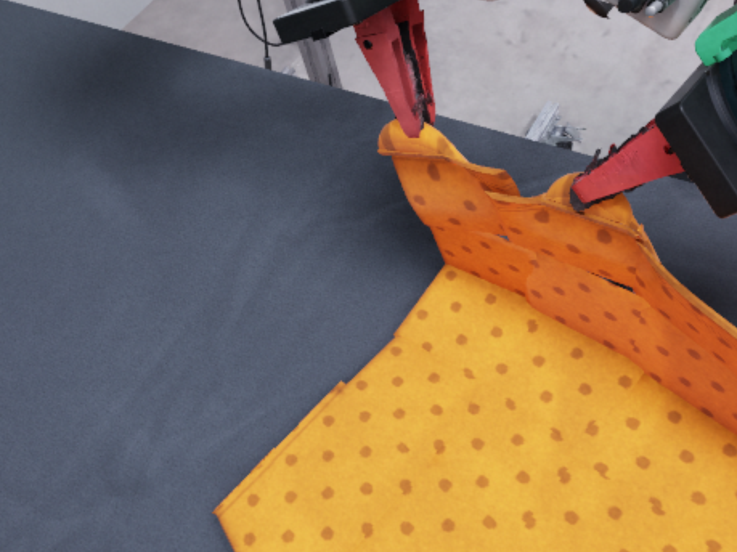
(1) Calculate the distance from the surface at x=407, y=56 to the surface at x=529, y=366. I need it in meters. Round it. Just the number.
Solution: 0.23
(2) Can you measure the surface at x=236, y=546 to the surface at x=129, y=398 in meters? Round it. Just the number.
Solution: 0.16
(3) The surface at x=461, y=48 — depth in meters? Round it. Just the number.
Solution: 2.14
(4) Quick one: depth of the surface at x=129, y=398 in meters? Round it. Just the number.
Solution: 0.60
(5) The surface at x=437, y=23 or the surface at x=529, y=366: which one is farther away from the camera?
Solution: surface at x=437, y=23
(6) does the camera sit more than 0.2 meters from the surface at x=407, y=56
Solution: yes
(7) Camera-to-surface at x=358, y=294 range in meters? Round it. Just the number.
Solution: 0.61
